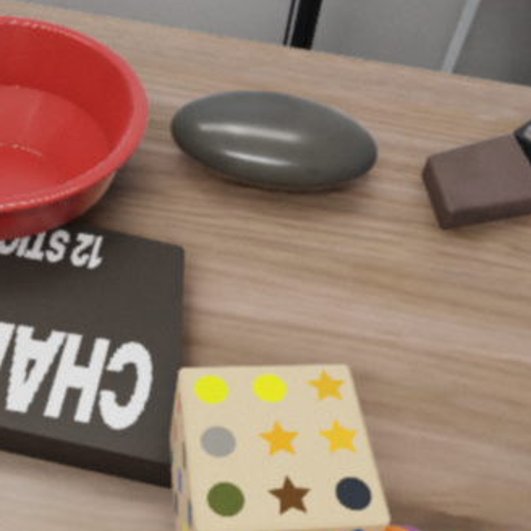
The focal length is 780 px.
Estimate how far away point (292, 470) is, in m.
0.252
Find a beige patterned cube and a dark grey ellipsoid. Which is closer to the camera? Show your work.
Beige patterned cube: at (293, 444), depth ≈ 25.8 cm
Dark grey ellipsoid: at (250, 123), depth ≈ 42.0 cm
Depths: 25.8 < 42.0
Closer: beige patterned cube
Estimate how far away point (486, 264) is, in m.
0.421
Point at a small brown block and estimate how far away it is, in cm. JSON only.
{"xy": [457, 174], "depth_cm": 44.2}
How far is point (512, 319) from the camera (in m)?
0.397
